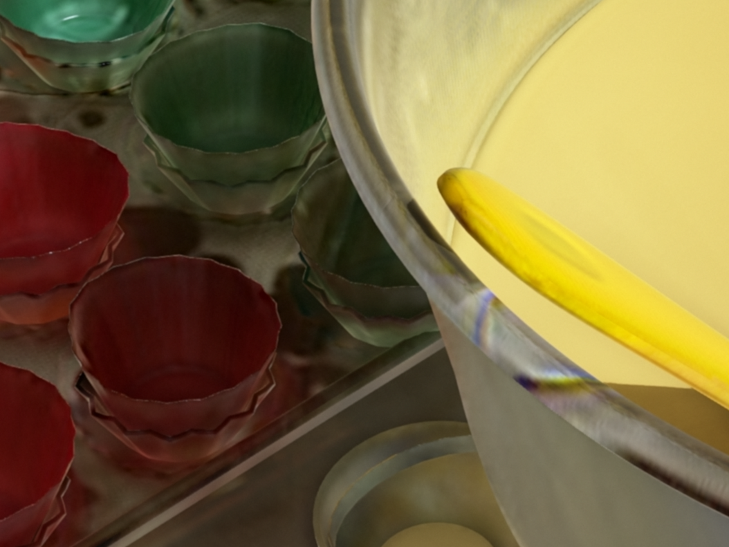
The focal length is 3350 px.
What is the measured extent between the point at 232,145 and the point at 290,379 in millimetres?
71

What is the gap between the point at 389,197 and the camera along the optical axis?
0.480 meters

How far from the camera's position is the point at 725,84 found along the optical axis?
1.959ft

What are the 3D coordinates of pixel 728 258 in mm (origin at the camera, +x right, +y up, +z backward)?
(61, 2, -562)

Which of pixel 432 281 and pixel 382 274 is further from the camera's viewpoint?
pixel 382 274

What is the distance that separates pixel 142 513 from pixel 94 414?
2.2cm

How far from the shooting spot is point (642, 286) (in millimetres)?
500

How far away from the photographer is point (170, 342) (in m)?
0.659

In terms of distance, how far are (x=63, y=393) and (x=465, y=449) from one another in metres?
0.085

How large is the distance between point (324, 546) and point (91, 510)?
0.172 ft

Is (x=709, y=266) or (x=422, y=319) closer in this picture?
(x=709, y=266)

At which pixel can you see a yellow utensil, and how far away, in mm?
(556, 265), 470 mm

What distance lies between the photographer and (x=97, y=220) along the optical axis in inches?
26.84

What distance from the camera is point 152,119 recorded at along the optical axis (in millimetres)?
698

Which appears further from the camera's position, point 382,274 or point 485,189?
point 382,274

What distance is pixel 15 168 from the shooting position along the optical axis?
687mm

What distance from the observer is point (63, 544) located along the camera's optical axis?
62.9 cm

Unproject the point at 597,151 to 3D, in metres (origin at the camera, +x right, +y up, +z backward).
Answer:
(0.041, 0.021, -0.584)
